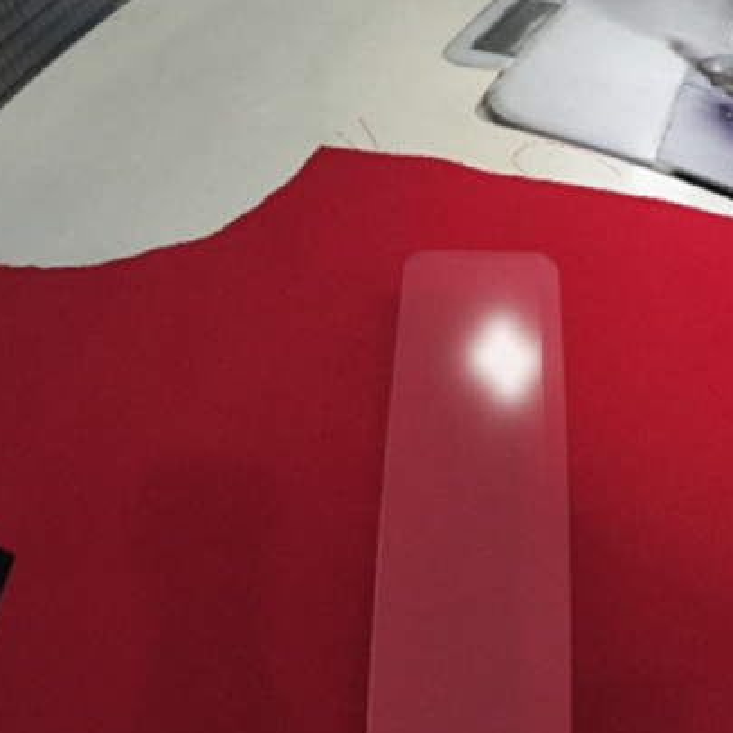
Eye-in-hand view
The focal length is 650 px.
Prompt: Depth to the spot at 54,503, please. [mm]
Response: 155 millimeters.

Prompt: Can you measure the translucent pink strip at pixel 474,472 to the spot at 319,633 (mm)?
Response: 47 millimeters.

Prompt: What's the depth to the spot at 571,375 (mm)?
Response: 150 millimeters.

